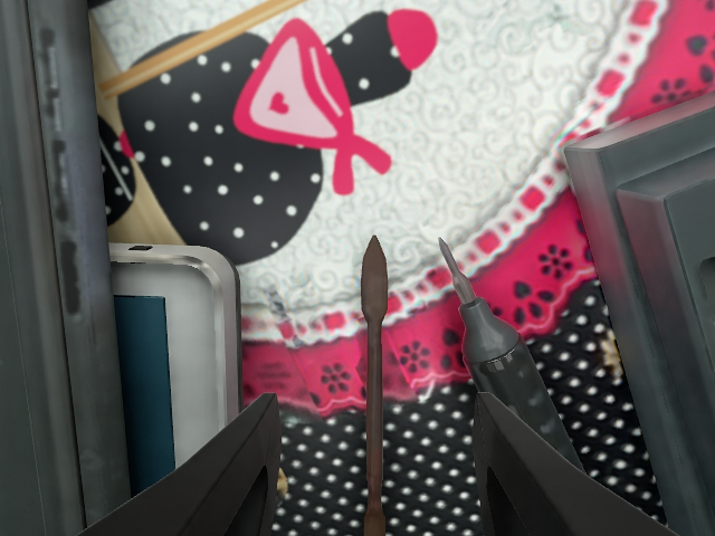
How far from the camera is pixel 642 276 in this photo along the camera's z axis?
11.9cm

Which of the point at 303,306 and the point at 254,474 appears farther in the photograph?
the point at 303,306

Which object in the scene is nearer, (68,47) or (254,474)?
(254,474)

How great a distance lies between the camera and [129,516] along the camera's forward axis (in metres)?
0.064

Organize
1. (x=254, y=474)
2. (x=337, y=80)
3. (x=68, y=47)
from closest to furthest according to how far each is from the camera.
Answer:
(x=254, y=474) < (x=68, y=47) < (x=337, y=80)

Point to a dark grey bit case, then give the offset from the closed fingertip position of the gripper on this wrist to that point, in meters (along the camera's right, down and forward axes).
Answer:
(650,140), offset (0.060, -0.060, 0.001)

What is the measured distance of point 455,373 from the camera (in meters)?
0.155

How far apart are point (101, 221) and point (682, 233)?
12.6 cm

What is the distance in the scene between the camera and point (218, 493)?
2.86 inches

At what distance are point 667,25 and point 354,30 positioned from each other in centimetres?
7.9

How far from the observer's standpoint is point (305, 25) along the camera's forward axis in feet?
0.435

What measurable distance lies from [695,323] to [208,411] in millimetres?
121

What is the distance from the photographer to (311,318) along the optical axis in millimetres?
152

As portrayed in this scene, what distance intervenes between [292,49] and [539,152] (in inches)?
2.78

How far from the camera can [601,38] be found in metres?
0.131

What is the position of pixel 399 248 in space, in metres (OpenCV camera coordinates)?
(0.012, -0.006, 0.146)

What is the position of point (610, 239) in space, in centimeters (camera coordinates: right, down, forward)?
(6.1, -0.7, 12.5)

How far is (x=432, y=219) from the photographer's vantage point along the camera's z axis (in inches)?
5.66
